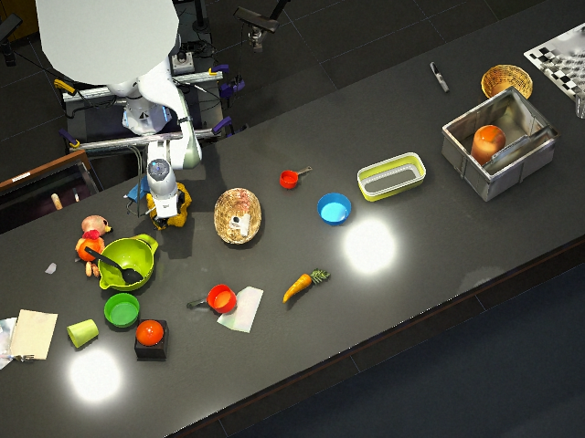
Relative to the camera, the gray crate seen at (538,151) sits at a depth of 12.9 ft.
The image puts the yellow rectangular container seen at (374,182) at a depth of 13.4 ft.
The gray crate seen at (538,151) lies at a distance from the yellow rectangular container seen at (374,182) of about 1.9 ft.
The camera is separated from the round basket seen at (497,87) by 14.0 ft.
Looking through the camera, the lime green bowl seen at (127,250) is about 12.9 ft away.
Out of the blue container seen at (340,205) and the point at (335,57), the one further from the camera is the point at (335,57).
